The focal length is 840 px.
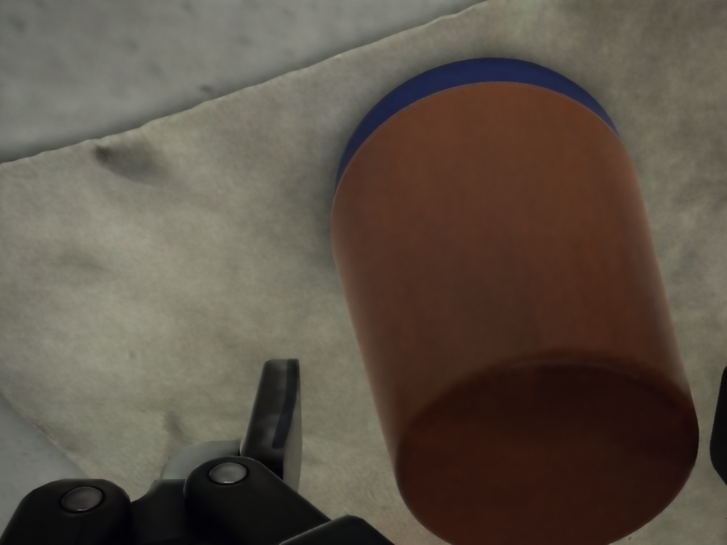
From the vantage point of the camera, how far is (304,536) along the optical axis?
3.75 inches

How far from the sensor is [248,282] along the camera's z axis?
24.5 centimetres

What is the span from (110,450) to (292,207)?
0.12 metres

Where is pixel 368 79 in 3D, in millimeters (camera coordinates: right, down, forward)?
(1, -48, 208)

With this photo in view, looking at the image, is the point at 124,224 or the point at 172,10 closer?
the point at 172,10

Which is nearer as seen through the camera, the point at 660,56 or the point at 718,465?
the point at 718,465

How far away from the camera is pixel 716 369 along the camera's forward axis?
266mm

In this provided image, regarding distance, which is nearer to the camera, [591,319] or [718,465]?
[591,319]

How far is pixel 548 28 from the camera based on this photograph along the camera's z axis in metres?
0.20

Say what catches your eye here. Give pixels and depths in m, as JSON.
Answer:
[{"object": "orange cup", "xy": [597, 438], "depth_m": 0.143}]

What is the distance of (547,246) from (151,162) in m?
0.11

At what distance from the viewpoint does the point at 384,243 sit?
0.563ft

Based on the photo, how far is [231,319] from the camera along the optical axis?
25.3 cm

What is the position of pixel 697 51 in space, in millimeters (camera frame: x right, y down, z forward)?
(82, -54, 206)

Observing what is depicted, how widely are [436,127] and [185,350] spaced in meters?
0.12

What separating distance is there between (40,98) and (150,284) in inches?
2.37

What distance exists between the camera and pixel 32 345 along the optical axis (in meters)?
0.25

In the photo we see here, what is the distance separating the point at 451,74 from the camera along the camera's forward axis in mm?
200
